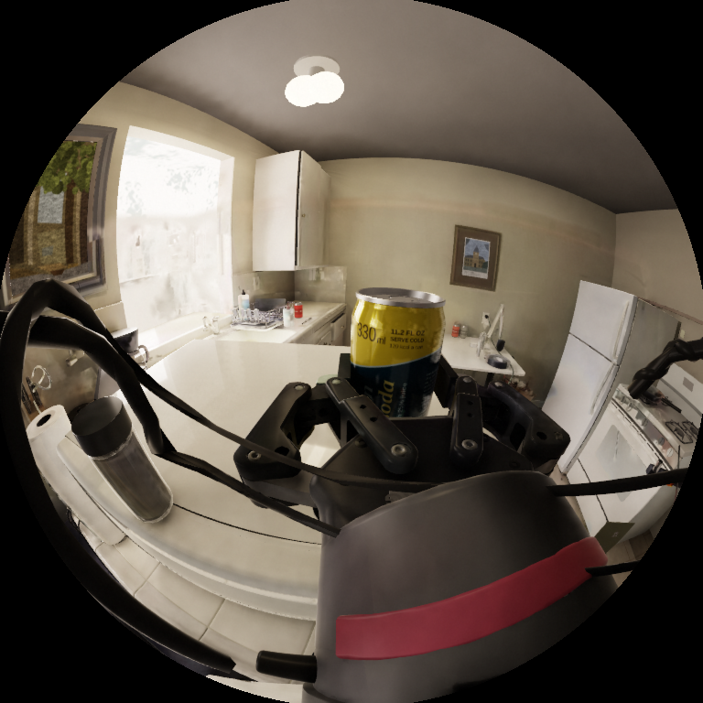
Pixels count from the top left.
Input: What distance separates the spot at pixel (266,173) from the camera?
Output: 1433 mm
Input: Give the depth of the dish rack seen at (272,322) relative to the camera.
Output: 1680 mm
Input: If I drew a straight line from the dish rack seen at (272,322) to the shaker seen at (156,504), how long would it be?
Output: 1655 mm
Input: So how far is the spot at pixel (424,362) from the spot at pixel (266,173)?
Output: 1991 mm
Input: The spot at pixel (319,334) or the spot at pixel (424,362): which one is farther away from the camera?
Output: the spot at pixel (319,334)
